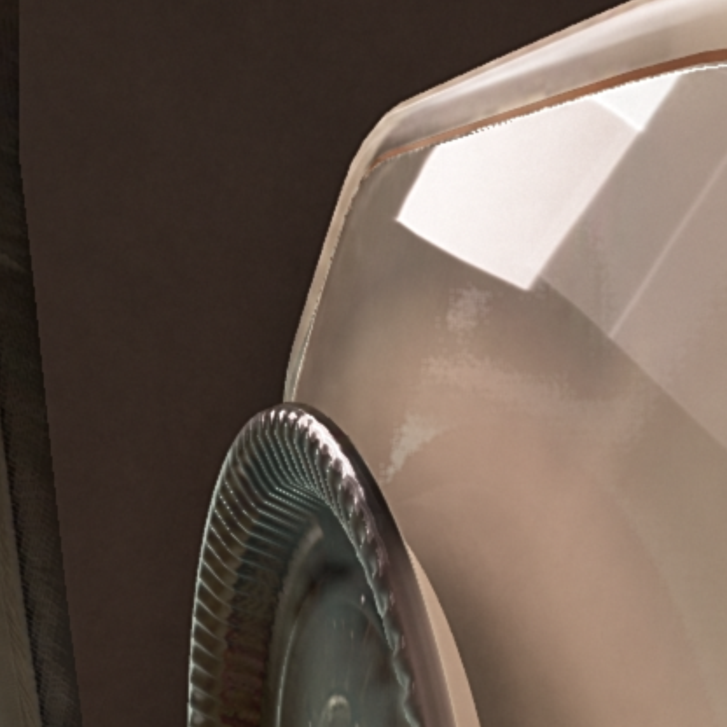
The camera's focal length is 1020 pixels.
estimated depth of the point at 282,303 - 15 inches
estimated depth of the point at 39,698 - 16 inches
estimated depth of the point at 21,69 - 13 inches
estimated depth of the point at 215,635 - 10 inches
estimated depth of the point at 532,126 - 7 inches
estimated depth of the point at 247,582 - 10 inches
